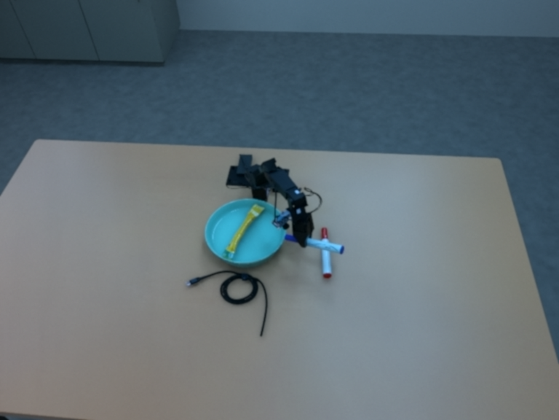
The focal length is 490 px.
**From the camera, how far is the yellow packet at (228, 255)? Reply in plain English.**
Relative to the camera, the yellow packet at (228, 255) sits at a depth of 108.5 centimeters.

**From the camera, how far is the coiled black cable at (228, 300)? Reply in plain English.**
Relative to the camera, the coiled black cable at (228, 300) sits at a depth of 104.9 centimeters.

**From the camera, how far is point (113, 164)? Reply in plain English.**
Relative to the camera, point (113, 164) sits at a depth of 134.3 centimeters.

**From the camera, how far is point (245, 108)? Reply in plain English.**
Relative to the camera, point (245, 108) sits at a depth of 269.8 centimeters.

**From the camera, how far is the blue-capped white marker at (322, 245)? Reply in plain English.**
Relative to the camera, the blue-capped white marker at (322, 245) sits at a depth of 103.6 centimeters.

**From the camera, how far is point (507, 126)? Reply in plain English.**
Relative to the camera, point (507, 126) sits at a depth of 253.1 centimeters.

